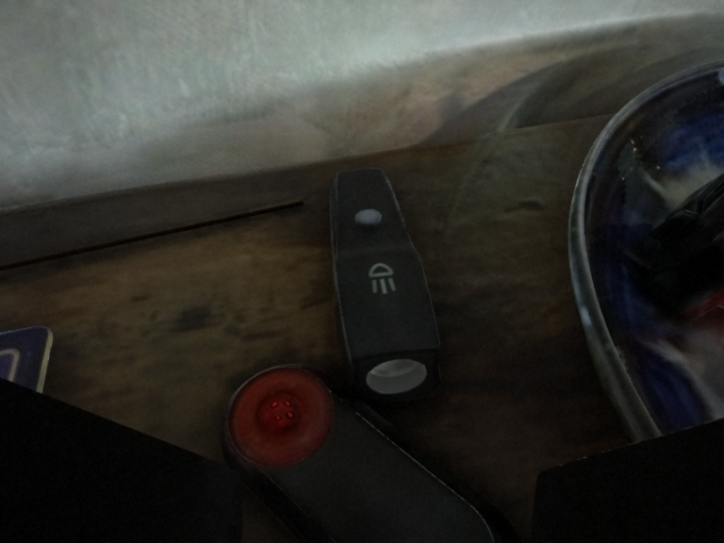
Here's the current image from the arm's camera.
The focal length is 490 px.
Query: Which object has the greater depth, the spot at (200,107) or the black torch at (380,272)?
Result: spot at (200,107)
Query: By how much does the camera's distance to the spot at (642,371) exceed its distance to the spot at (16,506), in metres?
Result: 0.121
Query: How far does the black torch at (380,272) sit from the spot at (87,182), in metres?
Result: 0.184
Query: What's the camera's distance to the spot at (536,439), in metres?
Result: 0.161
